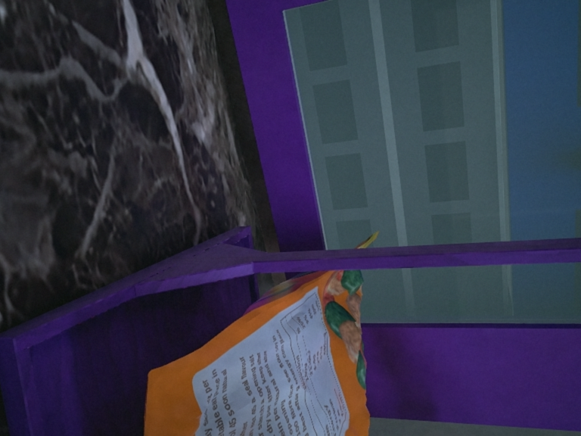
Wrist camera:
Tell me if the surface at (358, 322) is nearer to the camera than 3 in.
no

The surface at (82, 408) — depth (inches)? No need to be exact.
~4 in

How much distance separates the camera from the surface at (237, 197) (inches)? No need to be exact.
~8 in

